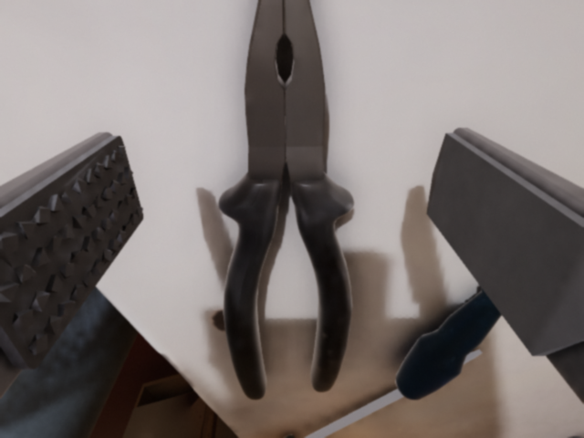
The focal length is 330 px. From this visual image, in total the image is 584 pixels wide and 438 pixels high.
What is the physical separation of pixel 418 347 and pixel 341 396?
3.02 inches

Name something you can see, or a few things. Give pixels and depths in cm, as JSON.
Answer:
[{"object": "blue handled screwdriver", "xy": [423, 375], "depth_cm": 18.1}, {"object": "pliers", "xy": [284, 132], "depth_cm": 11.3}]

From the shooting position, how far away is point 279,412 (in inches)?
9.39

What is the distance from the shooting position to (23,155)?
5.26 inches

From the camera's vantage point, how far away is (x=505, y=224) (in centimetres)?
6.1

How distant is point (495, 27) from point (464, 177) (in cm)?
7.5

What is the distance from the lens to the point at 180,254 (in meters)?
0.161

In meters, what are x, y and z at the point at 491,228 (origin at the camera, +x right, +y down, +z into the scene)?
(0.040, 0.002, 0.066)

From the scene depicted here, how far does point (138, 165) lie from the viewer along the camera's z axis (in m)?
0.137

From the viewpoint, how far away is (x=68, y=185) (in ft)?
0.206

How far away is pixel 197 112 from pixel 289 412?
218 mm

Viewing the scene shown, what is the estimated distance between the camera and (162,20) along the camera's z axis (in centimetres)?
11.0

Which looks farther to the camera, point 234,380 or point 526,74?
point 234,380

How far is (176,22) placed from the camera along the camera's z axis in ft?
0.363

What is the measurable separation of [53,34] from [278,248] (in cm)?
11.9

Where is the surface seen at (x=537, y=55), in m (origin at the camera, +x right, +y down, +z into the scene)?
(0.089, -0.059, 0.118)

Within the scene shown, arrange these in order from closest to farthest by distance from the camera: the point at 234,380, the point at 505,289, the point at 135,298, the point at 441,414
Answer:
the point at 505,289
the point at 135,298
the point at 234,380
the point at 441,414

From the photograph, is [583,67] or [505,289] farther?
[583,67]
